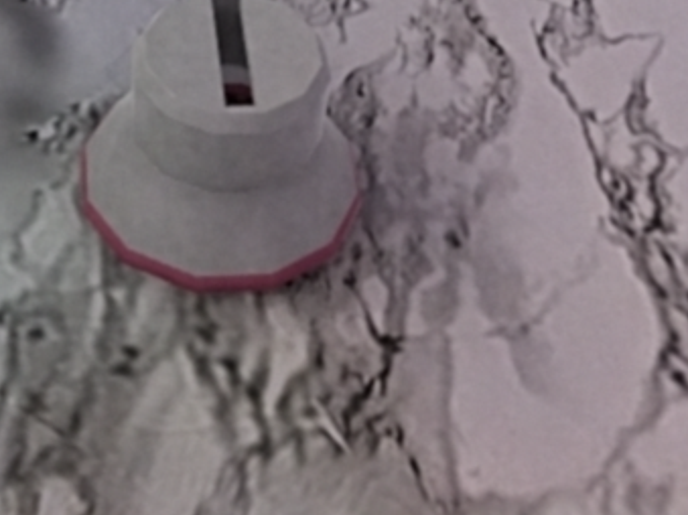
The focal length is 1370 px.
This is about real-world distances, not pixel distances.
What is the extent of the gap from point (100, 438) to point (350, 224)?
3.31 inches

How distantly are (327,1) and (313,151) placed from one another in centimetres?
8.2

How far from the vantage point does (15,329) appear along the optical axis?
1.000ft

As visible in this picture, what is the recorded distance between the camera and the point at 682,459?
1.012 ft

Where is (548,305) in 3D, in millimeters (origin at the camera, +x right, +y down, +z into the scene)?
(48, 11, 330)

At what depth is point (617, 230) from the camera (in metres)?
0.348

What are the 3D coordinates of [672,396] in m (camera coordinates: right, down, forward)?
(0.074, 0.032, 0.319)

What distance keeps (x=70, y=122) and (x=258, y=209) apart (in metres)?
0.065

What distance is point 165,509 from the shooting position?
0.927ft

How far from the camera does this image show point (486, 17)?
15.42 inches

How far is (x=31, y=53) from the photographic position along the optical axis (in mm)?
359

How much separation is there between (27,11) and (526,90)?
0.137 metres

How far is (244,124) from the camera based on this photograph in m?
0.294

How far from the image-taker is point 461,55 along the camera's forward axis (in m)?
0.380
